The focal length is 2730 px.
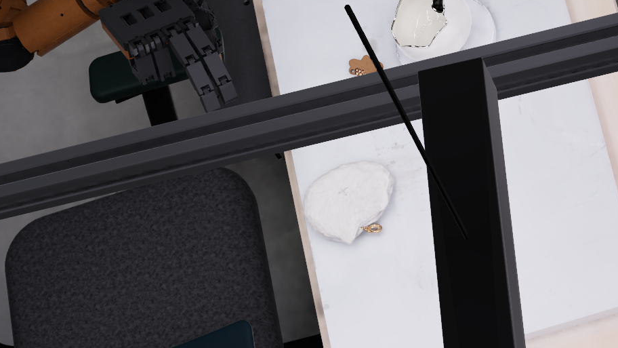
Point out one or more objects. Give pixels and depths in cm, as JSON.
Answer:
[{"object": "white furry round pouch", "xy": [359, 187], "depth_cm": 442.7}]

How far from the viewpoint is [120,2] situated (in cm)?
443.4

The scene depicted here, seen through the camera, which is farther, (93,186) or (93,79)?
(93,79)

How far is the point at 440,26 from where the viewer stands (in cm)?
455.7

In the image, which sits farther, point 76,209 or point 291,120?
point 76,209

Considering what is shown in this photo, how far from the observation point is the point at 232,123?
2.617m

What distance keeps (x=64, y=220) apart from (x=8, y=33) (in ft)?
1.229

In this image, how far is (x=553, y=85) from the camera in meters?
2.561

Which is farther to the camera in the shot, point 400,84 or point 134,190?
point 134,190

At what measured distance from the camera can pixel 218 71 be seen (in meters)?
4.311

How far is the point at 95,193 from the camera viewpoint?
2.652 meters

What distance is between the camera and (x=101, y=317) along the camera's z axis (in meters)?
4.725

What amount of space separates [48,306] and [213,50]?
0.692 metres

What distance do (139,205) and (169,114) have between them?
0.191 meters

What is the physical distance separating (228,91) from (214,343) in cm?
40.2

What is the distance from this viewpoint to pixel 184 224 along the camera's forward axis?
187.82 inches

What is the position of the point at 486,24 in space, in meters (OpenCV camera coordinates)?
(0.296, -0.249, 4.534)

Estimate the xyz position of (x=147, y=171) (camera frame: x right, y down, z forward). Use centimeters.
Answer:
(-15.7, -0.3, 264.2)
